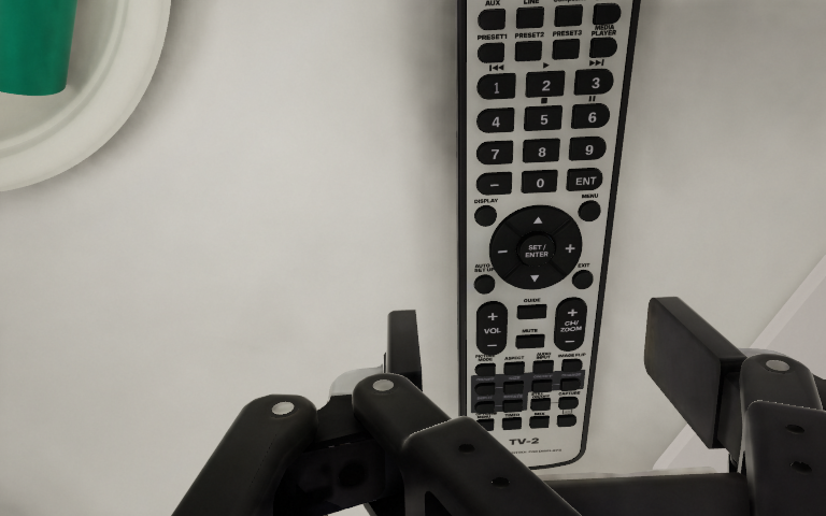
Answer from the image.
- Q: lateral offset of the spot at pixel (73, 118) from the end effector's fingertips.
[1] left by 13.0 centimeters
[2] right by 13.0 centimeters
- 1
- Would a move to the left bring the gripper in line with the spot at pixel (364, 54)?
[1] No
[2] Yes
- 2
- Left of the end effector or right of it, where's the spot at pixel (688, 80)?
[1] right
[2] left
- 1
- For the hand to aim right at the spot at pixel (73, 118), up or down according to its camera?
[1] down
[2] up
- 2
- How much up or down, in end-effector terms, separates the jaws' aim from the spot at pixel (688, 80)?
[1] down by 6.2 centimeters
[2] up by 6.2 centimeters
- 2
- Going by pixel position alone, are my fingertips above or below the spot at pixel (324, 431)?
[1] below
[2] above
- 2
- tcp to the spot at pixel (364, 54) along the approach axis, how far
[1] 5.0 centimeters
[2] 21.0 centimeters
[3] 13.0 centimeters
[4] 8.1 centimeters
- 1
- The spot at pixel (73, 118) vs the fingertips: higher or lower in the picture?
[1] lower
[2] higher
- 2
